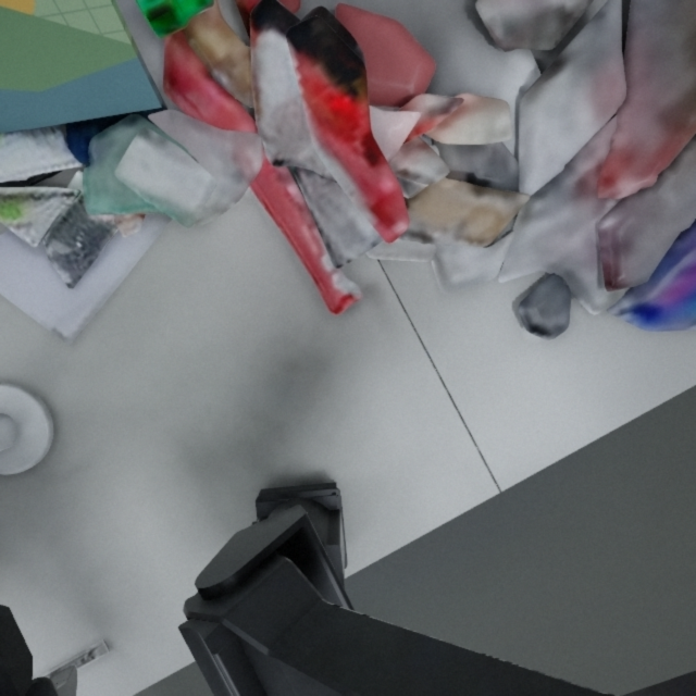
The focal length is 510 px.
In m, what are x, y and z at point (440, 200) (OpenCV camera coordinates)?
(0.068, -0.108, 0.373)

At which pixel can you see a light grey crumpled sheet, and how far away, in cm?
[576,94], 35.8 cm

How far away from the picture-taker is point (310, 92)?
31.6 cm

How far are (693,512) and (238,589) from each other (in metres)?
1.428

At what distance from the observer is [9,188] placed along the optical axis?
0.361m

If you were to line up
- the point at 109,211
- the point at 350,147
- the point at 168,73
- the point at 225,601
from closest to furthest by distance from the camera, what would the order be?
the point at 225,601
the point at 350,147
the point at 168,73
the point at 109,211

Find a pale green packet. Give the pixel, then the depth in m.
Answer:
(137, 162), 0.352 m

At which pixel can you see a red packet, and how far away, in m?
(337, 113), 0.311 m

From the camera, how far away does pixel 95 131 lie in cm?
35.9

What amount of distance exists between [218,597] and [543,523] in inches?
47.91

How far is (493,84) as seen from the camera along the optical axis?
36.0cm

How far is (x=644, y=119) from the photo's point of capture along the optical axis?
14.20 inches

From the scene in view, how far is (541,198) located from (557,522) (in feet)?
3.747

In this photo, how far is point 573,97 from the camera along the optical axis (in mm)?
358

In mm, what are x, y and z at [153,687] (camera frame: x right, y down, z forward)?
(-507, 887, 1332)

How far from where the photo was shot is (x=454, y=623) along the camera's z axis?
4.346 ft

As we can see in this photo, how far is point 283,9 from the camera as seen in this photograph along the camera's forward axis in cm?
32.3

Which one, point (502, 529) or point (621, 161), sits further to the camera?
point (502, 529)

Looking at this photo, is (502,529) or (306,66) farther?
(502,529)

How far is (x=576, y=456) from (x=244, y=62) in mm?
1228

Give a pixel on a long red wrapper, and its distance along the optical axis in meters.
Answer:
(282, 206), 0.371 meters
